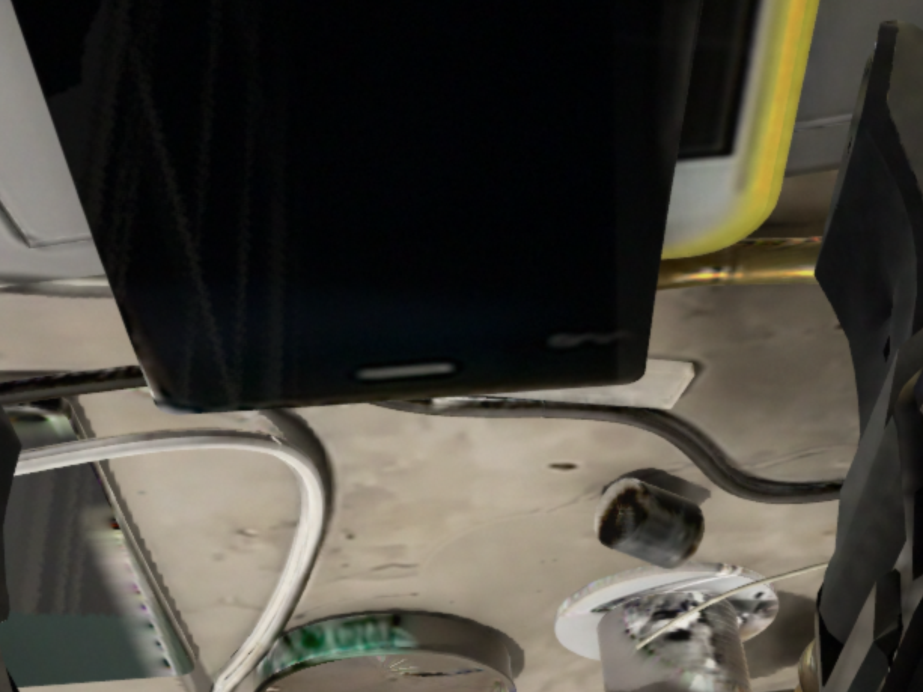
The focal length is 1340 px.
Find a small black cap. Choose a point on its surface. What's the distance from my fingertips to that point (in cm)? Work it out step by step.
Where the fingertips would meet: pixel (377, 45), depth ~ 13.1 cm
Small black cap: pixel (625, 513), depth ~ 24.7 cm
Ahead = object depth - fingertip depth = 24.7 - 13.1 = 11.6 cm
Right of the fingertips ~ 4.4 cm
Down from the fingertips ~ 7.3 cm
Distance = sqrt(ahead**2 + right**2 + down**2) = sqrt(11.6**2 + 4.4**2 + 7.3**2) = 14.4 cm
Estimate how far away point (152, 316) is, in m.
0.168
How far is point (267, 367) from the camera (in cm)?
17.7
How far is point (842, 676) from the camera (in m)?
0.087
